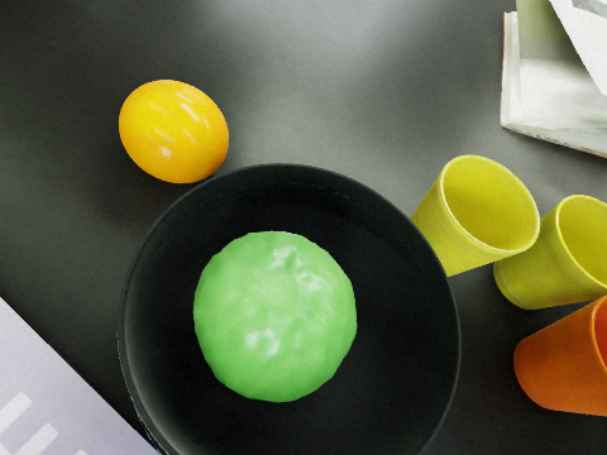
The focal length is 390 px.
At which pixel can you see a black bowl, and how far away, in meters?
[239,196], 0.227 meters

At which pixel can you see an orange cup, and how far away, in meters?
(584, 348), 0.238 meters

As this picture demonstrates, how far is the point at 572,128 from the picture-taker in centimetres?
43.1

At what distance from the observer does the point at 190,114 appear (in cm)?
26.2

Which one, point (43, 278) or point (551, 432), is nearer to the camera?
point (43, 278)

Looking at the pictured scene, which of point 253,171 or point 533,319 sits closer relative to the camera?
point 253,171

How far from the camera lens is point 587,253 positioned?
319 mm

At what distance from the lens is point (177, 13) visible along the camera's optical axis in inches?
15.42

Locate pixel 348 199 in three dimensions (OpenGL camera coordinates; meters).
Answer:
(0.028, 0.017, -0.238)

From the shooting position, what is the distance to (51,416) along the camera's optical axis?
214 millimetres

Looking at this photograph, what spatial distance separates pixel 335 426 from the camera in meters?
0.208

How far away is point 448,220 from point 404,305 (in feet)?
0.208

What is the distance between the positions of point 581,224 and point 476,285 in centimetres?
9.5

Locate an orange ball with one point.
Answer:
(163,129)

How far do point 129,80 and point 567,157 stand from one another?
474mm

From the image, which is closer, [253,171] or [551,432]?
[253,171]

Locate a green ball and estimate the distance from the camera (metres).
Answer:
(272, 348), 0.155 metres

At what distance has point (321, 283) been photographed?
166 mm

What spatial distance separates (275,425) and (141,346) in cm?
8.2

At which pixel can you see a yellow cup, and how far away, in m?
(592,231), 0.312 m

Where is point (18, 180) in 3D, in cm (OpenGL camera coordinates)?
(-19.9, 3.3, -27.2)

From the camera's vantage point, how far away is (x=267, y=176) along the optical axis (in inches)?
8.89
